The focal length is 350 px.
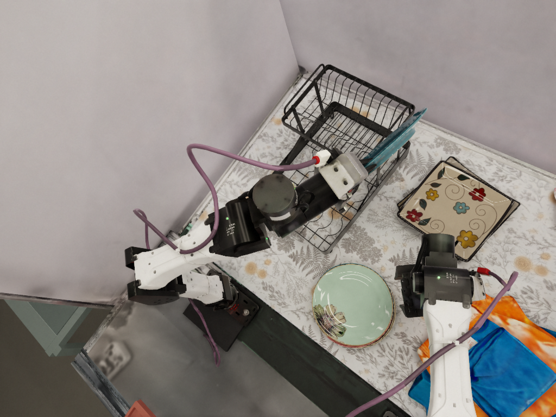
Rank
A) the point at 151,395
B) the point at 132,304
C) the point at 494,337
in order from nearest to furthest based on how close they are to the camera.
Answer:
the point at 494,337, the point at 151,395, the point at 132,304

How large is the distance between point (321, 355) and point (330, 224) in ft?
1.197

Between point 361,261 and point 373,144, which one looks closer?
point 361,261

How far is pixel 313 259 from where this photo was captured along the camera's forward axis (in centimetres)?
102.7

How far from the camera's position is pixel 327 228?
1.047 meters

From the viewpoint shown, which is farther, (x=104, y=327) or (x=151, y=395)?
(x=104, y=327)

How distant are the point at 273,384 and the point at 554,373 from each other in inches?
25.17

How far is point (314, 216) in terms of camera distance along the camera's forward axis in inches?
21.26

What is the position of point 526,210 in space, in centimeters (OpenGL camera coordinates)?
(65.6, -0.5, -92.5)

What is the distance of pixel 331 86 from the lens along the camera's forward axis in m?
1.232

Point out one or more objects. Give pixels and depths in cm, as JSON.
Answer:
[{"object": "blue plate", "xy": [406, 130], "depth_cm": 55.9}, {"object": "square floral plate", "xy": [483, 206], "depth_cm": 92.5}, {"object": "green plate", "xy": [346, 295], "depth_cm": 90.6}, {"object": "black dish rack", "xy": [319, 122], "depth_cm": 111.4}]

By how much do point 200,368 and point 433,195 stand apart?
82.3 centimetres

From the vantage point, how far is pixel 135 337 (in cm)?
109.3

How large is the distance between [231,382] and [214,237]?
2.035 feet

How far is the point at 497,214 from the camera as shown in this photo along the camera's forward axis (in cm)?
90.2

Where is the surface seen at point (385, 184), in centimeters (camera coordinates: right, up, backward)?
(32.2, 7.0, -104.5)

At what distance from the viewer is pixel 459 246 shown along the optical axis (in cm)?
90.2

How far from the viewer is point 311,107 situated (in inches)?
47.36
